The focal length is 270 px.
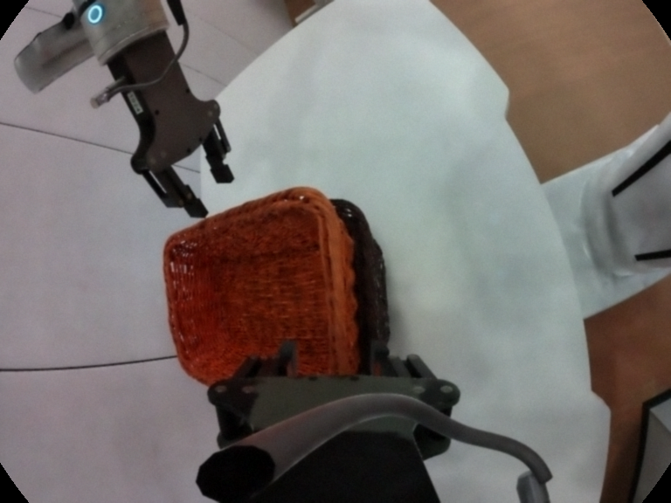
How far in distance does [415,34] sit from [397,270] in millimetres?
352

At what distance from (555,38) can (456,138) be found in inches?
50.23

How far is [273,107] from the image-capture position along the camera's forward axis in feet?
1.492

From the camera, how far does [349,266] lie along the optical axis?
20.8cm

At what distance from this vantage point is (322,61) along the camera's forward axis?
40.0cm

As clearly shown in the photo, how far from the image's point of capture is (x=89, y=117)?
34.8 cm

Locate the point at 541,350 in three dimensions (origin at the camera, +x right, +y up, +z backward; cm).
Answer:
(21.1, -10.2, -21.2)

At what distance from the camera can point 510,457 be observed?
20.5 centimetres

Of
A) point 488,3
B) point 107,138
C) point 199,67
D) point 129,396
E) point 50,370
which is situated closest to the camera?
point 50,370

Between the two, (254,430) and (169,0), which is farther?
(169,0)

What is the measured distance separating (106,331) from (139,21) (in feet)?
1.402

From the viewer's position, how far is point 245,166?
1.567 ft

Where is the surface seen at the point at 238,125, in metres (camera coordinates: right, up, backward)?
(-0.204, 0.266, -0.510)

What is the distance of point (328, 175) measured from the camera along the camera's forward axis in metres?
0.372

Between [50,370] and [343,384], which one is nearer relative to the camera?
[343,384]

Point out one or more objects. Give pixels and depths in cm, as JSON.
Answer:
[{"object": "orange basket", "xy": [324, 216], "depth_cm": 18.2}]

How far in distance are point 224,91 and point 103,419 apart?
743 mm

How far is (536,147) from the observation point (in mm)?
785
